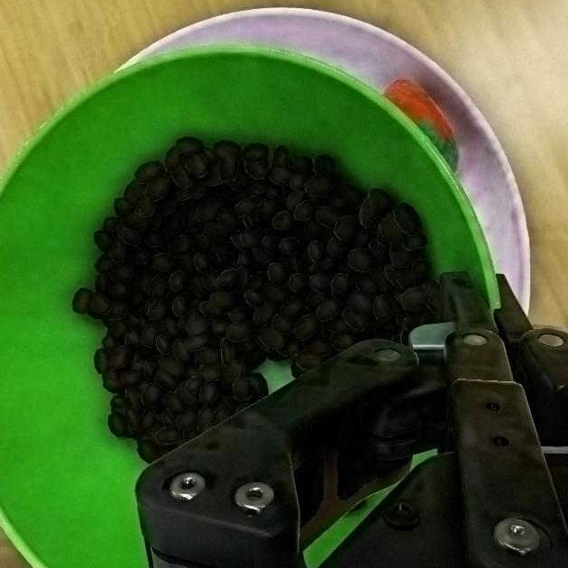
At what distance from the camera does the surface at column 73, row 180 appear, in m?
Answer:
I'd estimate 0.210 meters.
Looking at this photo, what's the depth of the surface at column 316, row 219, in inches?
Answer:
That's 8.3 inches.
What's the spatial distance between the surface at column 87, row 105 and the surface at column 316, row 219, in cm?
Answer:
Straight line: 7.6 centimeters.
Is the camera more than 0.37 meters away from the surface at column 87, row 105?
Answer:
nope
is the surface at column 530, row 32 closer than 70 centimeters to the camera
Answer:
yep
